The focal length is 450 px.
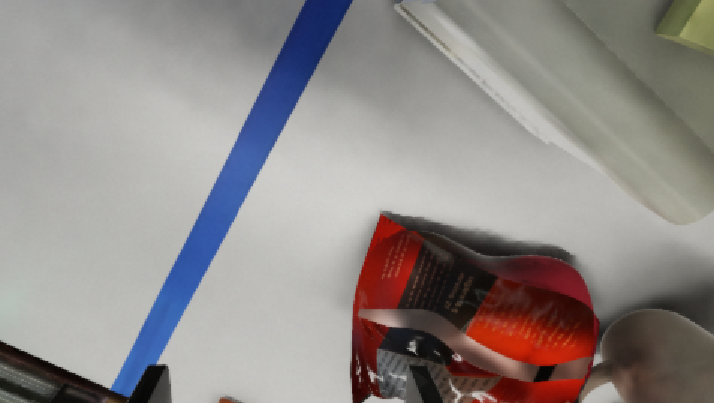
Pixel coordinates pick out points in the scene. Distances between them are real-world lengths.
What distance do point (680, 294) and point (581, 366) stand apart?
10.3 cm

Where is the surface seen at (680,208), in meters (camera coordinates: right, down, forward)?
(0.105, 0.002, 0.160)

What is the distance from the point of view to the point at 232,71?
0.881 feet

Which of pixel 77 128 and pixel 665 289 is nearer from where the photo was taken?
pixel 77 128

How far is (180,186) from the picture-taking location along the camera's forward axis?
29.6 centimetres

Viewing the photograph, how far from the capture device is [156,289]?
12.91 inches

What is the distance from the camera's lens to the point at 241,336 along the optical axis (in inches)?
13.62

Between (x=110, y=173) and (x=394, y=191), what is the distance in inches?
7.67

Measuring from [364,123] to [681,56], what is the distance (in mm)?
171

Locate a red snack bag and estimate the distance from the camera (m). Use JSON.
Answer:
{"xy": [430, 294], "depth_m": 0.284}

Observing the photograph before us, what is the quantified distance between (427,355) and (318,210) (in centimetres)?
11.4

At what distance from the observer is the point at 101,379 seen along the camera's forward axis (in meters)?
0.36

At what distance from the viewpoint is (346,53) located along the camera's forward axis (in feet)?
0.88

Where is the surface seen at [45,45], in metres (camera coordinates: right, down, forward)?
(-0.194, -0.097, 0.258)

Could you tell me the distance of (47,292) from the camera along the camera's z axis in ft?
1.07

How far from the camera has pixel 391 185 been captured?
0.986 feet

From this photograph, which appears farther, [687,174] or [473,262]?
[473,262]

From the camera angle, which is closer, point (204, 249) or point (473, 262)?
point (473, 262)
